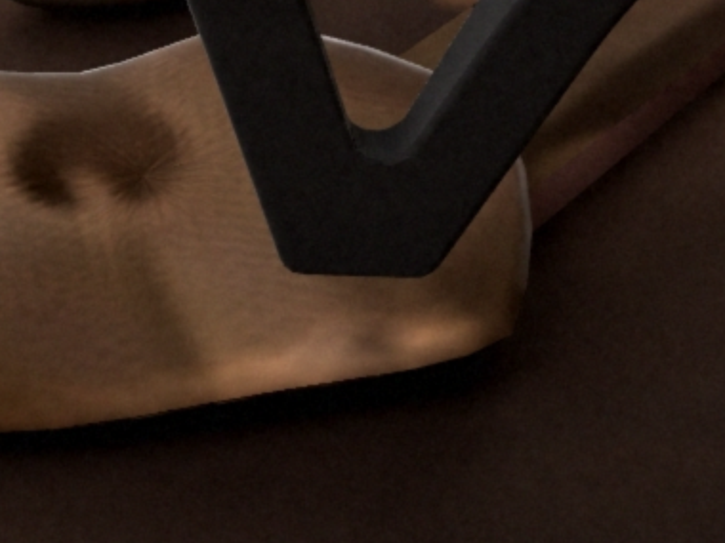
Operator: please estimate depth for the spot at (220, 513)
1. 0.439 m 2. 0.259 m
Robot: 1. 0.439 m
Operator: How far apart, point to point, are the spot at (287, 126) and the spot at (514, 505)?
1. 0.051 m 2. 0.265 m 3. 0.088 m 4. 0.153 m
Robot: 1. 0.051 m
Operator: What is the distance between the camera and the spot at (514, 505)?
1. 0.050 m 2. 0.103 m 3. 0.213 m 4. 0.440 m
Robot: 4. 0.440 m
Operator: What's the depth of the spot at (643, 332) in this frame?
1. 0.464 m 2. 0.777 m 3. 0.277 m 4. 0.165 m
Robot: 1. 0.464 m
